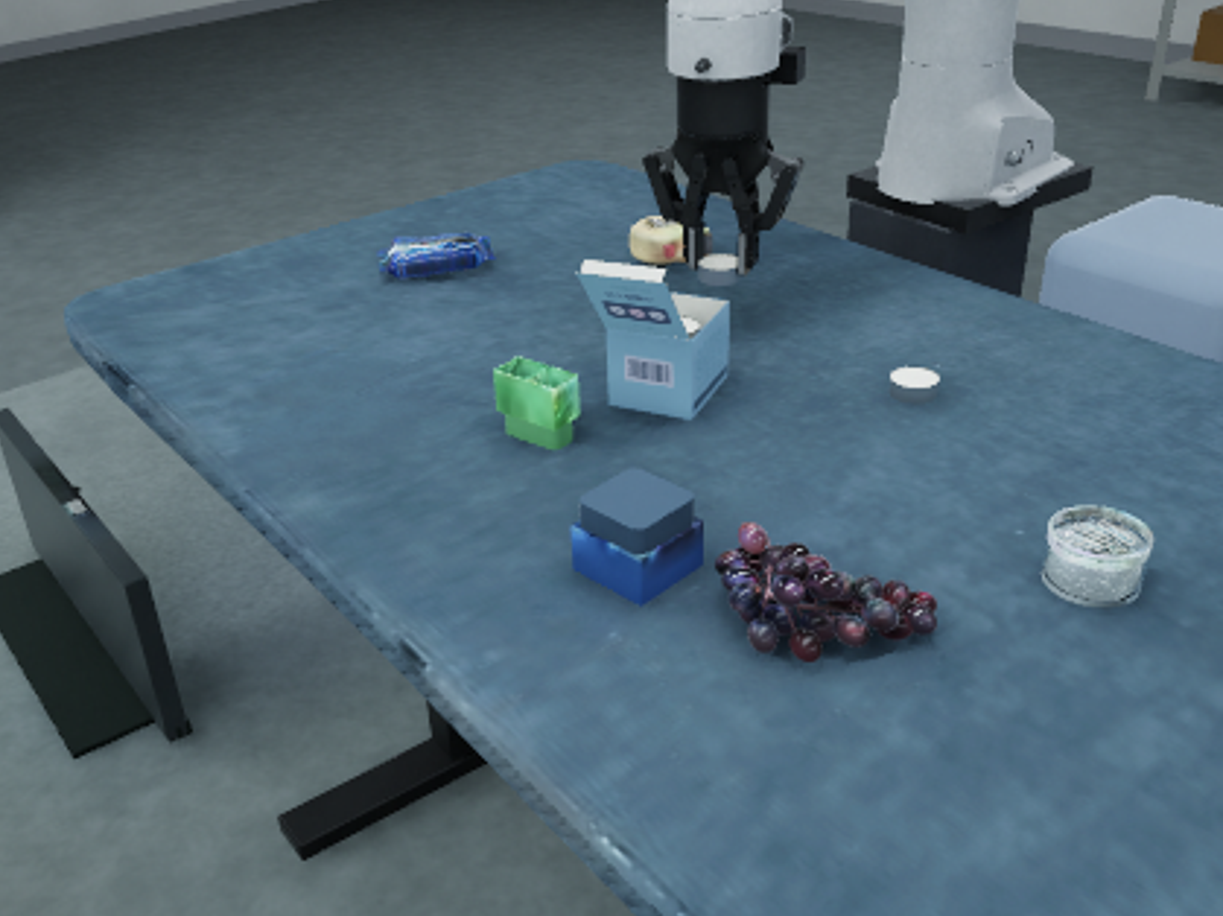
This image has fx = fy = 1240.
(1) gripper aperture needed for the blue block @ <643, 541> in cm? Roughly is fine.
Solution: Around 9 cm.
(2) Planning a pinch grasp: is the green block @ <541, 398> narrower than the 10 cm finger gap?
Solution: Yes.
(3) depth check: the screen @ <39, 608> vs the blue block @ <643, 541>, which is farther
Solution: The screen.
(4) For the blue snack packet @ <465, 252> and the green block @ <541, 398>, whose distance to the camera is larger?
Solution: The blue snack packet.
